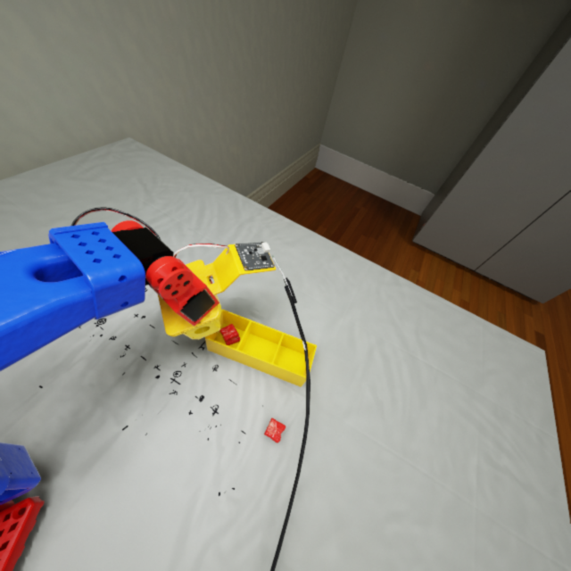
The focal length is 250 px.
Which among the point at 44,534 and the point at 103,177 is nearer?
the point at 44,534

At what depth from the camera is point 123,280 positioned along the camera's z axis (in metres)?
0.142

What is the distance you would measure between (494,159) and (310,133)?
1161mm

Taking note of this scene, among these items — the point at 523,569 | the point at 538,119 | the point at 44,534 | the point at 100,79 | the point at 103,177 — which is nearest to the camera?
the point at 44,534

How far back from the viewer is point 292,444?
0.302 m

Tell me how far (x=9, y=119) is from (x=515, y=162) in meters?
1.890

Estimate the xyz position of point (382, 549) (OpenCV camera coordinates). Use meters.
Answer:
(0.102, 0.277, 0.260)

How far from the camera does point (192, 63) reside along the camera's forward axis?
2.570 ft

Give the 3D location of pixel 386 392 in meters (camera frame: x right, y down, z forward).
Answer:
(0.148, 0.156, 0.361)

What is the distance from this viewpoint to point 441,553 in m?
0.266

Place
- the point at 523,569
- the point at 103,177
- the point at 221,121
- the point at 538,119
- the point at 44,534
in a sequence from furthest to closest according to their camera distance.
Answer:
the point at 538,119
the point at 221,121
the point at 103,177
the point at 523,569
the point at 44,534

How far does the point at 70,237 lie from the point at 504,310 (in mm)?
2093

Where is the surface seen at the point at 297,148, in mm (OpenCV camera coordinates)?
(87, -985, 1780)

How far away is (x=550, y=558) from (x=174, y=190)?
2.634ft

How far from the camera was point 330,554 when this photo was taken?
0.824ft

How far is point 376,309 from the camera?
450 mm

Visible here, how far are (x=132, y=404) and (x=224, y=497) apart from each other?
0.149 meters

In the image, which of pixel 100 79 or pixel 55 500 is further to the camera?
pixel 100 79

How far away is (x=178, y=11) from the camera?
2.218ft

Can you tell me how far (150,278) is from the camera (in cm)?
15.9

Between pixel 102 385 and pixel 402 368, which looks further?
pixel 402 368

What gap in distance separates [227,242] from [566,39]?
5.154 ft

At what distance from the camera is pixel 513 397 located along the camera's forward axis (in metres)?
0.390
